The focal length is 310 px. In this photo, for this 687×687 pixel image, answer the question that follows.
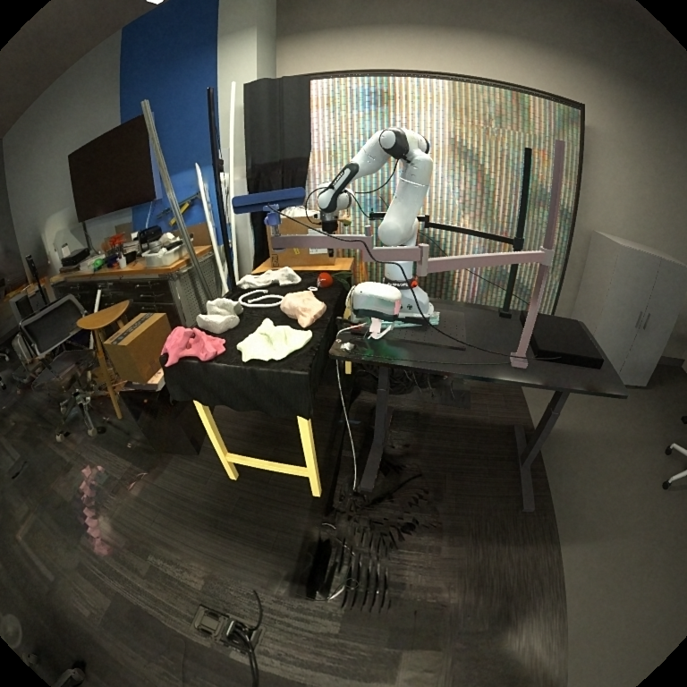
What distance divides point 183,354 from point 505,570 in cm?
168.3

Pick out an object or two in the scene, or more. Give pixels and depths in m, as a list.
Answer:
- black desk (596, 378): 0.918 m
- grey rail (164, 175): 1.549 m
- mesh chair (41, 336): 1.361 m
- cardboard box (139, 350): 1.356 m
- pale green cloth (269, 340): 1.106 m

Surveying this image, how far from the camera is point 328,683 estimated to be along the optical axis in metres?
0.677

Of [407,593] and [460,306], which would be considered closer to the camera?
[407,593]

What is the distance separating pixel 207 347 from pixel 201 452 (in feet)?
3.422

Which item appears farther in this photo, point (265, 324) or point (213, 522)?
point (213, 522)

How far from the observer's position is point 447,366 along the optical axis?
3.380ft

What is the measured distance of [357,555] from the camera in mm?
1200

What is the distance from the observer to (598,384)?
89.1 cm

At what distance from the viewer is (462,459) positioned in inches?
64.72

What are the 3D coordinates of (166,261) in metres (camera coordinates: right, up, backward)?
(-1.191, 0.552, -1.816)

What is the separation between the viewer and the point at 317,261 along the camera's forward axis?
1827 mm

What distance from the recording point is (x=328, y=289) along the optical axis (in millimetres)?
1514

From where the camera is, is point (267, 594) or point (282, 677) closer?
point (282, 677)

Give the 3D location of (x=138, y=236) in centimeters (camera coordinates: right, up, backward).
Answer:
(-174.8, 91.0, -214.1)

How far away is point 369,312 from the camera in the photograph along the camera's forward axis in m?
1.079

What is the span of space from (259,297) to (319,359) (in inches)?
22.06

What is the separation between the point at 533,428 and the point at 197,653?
2283 mm
